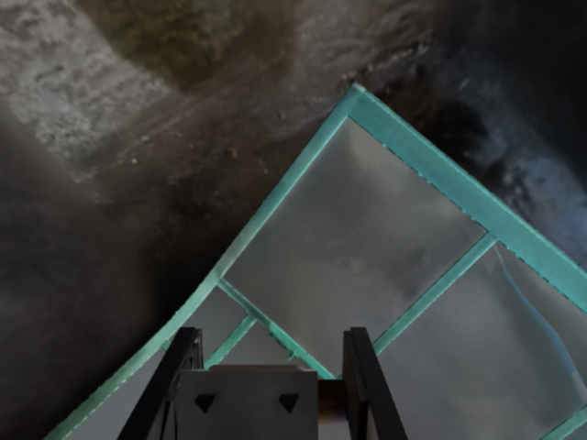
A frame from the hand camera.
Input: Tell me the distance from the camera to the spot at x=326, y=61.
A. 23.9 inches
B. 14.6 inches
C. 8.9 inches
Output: C.
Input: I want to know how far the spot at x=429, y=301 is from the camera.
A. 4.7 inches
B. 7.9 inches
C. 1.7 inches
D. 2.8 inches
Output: B.
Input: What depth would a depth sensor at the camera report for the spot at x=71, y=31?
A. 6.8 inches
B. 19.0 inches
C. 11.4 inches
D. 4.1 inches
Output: A.
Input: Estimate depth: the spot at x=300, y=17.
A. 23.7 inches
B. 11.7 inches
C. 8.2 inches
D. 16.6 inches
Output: C.
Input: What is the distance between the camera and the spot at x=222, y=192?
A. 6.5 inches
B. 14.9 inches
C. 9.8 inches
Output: C.
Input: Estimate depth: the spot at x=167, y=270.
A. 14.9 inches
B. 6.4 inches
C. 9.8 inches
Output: C.
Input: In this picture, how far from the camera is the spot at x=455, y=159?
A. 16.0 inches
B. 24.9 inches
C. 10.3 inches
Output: C.
